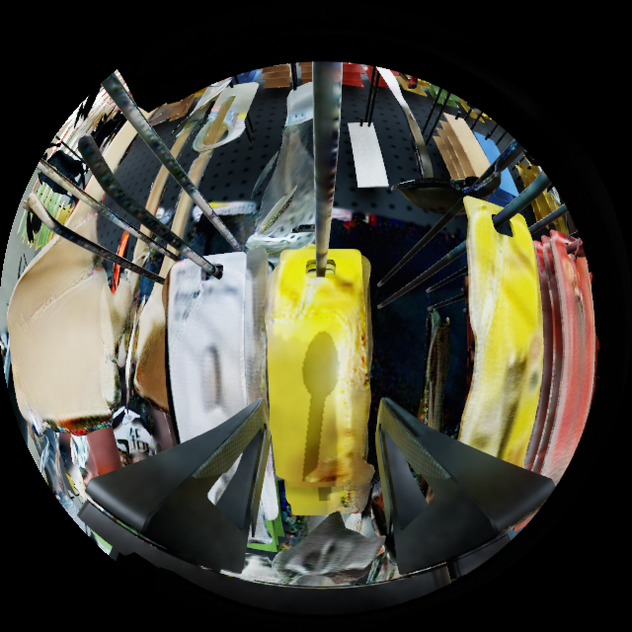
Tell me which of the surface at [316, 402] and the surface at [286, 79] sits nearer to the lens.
the surface at [316, 402]
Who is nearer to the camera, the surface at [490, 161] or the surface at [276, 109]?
the surface at [490, 161]
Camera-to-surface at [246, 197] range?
~0.306 m
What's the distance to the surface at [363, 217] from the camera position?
~0.297 m
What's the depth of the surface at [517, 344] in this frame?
~0.063 m
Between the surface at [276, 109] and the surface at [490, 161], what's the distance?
~0.447 m
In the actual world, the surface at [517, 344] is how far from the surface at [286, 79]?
~0.658 m
